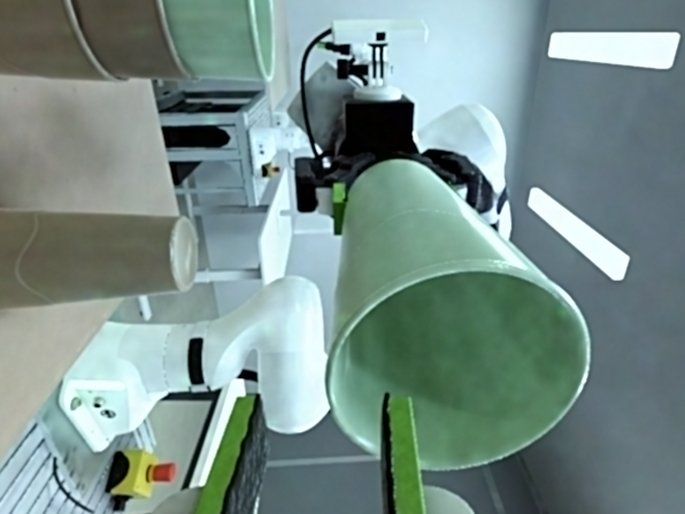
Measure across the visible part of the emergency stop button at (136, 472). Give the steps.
Real size ≈ 10.5 cm
Endpoints: (123, 449), (149, 496)
Apparent size = √((149 - 123)² + (496 - 449)²) = 54 px
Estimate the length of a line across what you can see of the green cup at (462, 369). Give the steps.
Real size ≈ 10.2 cm
Endpoints: (339, 257), (537, 438)
Apparent size = √((537 - 339)² + (438 - 257)²) = 268 px
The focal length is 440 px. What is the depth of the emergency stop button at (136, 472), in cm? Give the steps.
Depth = focal length × real size / apparent size = 440 × 10.5 / 54 = 85.6 cm
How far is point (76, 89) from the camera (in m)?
0.503
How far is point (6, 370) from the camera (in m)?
0.385
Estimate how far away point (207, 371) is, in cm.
68.9
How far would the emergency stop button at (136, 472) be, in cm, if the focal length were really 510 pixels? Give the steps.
Depth = focal length × real size / apparent size = 510 × 10.5 / 54 = 99.2 cm
